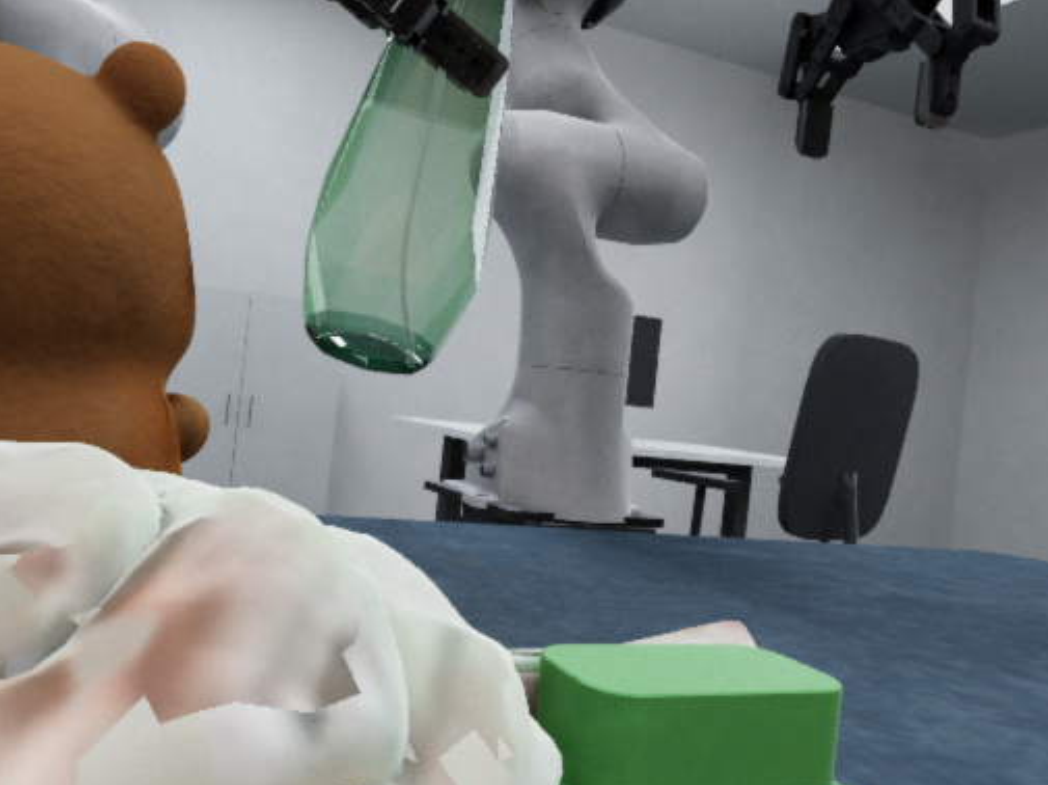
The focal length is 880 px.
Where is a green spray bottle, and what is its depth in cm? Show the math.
Position in the image: (387, 194)
Edge pixels: (363, 369), (444, 70)
Span in pixels = sqrt((444 - 363)**2 + (369 - 70)**2) = 310 px
Real span ~ 15.1 cm
Depth = focal length * real span / span in pixels = 880 * 15.1 / 310 = 42.9 cm
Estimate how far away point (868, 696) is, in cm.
36.7
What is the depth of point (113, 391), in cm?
21.7
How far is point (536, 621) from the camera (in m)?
0.433
